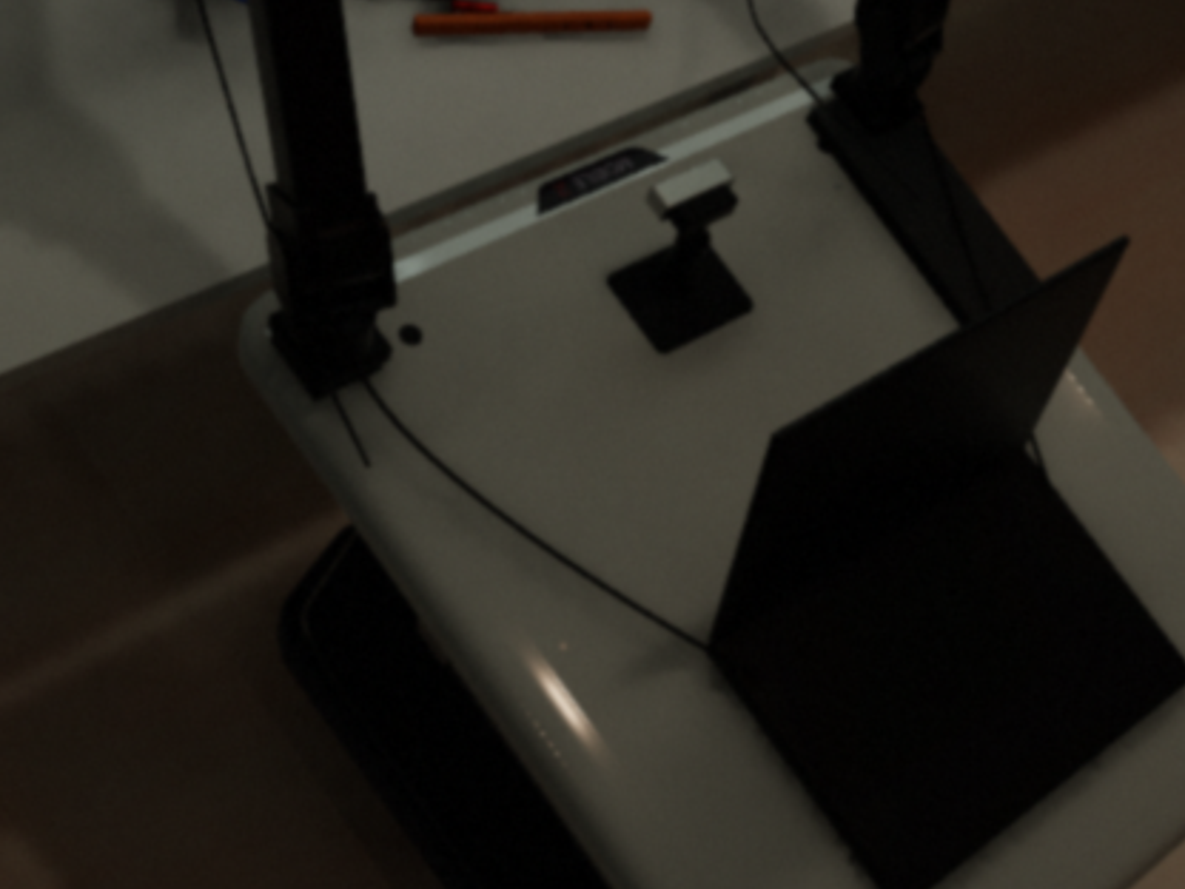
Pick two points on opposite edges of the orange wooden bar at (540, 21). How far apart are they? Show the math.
Physical size ~ 22.4 cm
Edges: (410, 25), (652, 19)
Size in pixels = sqrt((652 - 410)**2 + (25 - 19)**2) = 242 px
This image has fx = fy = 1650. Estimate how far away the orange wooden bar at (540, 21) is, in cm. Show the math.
Depth = focal length * physical size / size in pixels = 1650 * 22.4 / 242 = 152.7 cm
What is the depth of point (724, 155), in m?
1.50
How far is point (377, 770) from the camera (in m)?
1.86
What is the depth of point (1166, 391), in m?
2.63
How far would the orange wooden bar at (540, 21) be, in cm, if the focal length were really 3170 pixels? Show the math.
Depth = focal length * physical size / size in pixels = 3170 * 22.4 / 242 = 293.4 cm
